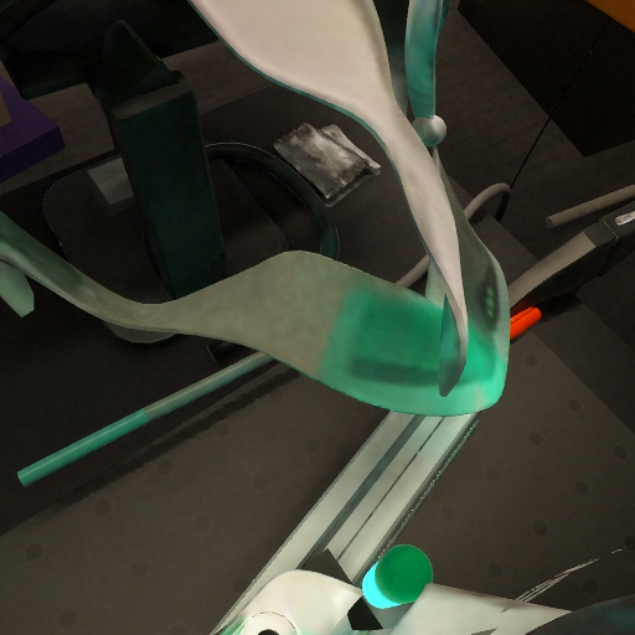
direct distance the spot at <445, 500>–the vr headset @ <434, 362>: 4.6 in
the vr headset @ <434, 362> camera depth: 5.4 in
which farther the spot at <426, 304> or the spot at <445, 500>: the spot at <445, 500>
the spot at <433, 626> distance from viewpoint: 4.0 in
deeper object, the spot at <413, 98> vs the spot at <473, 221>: the spot at <473, 221>
